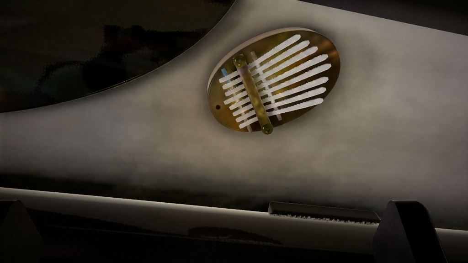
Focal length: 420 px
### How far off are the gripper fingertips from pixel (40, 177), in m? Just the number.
0.154

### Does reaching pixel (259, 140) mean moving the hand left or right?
right

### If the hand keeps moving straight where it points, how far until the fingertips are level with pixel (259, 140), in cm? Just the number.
9.1

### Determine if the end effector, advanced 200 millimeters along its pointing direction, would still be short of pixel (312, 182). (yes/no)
no

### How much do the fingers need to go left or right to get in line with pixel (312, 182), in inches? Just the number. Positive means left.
-2.1

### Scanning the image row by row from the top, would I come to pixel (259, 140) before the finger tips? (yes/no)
yes

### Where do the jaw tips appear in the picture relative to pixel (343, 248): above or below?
above

